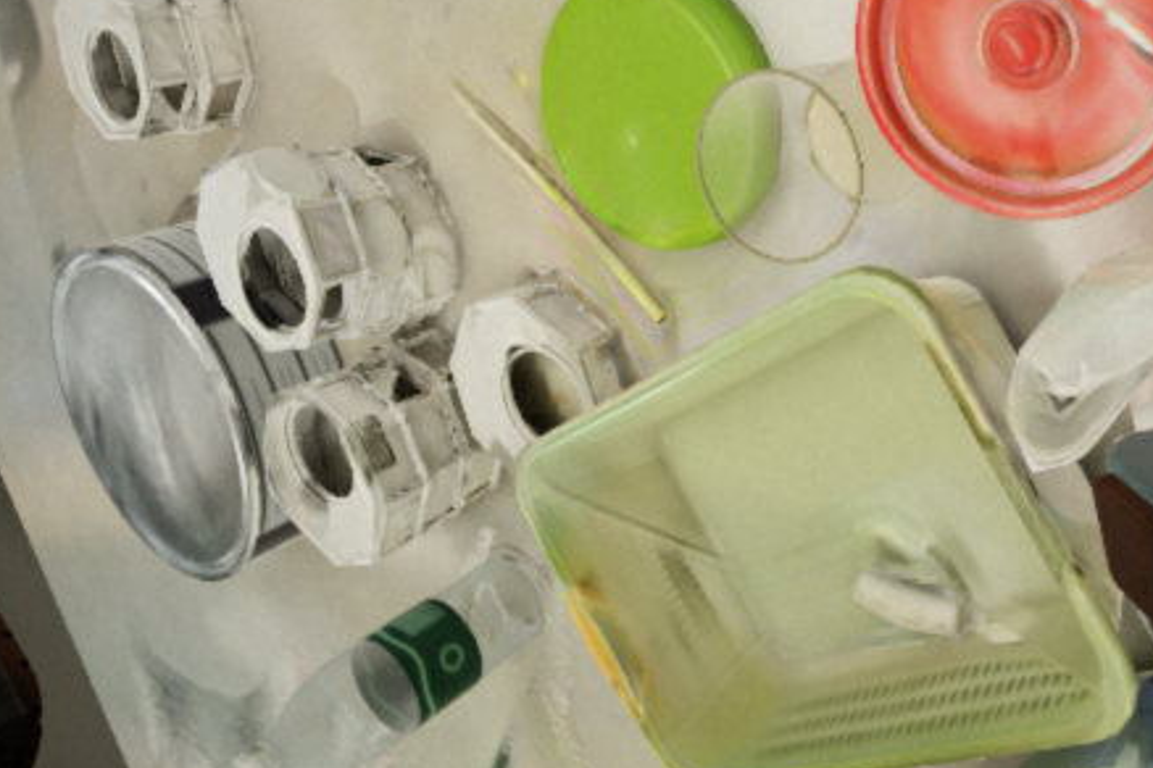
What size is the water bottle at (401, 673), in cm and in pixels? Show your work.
Real size ≈ 18.6 cm
Edges: (282, 761), (531, 578)
Size in pixels = √((531 − 282)² + (761 − 578)²) = 309 px
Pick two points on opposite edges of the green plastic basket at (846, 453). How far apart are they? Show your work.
Real size ≈ 20.8 cm
Edges: (714, 339), (948, 762)
Size in pixels = √((948 − 714)² + (762 − 339)²) = 483 px
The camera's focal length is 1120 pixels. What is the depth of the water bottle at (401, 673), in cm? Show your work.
Distance = focal length × real size / size in pixels = 1120 × 18.6 / 309 = 67.4 cm
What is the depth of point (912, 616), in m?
0.560
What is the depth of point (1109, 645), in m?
0.420
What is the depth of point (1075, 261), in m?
0.480
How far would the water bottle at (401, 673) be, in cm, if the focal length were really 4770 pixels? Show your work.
Distance = focal length × real size / size in pixels = 4770 × 18.6 / 309 = 287.1 cm
